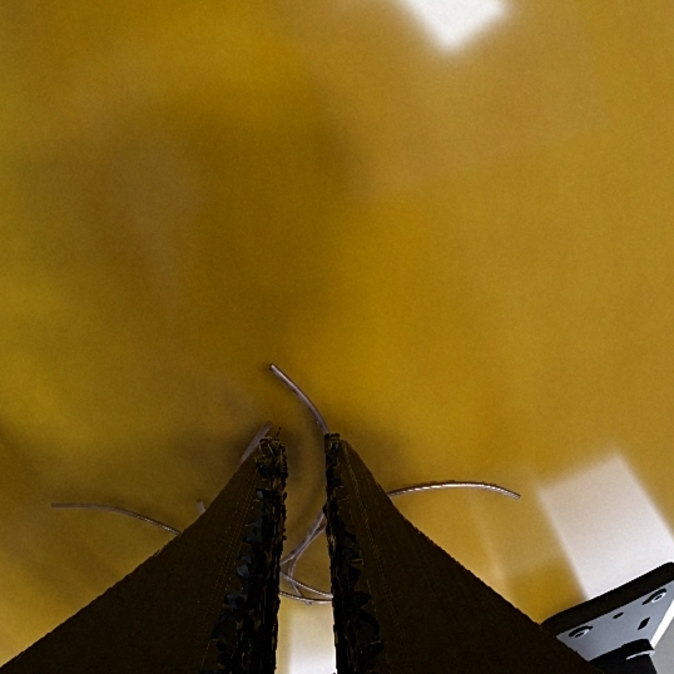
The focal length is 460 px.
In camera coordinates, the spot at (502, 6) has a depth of 6 centimetres.
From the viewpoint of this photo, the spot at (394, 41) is 6 centimetres away.
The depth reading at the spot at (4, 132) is 7 centimetres.
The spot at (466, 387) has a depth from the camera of 10 centimetres.
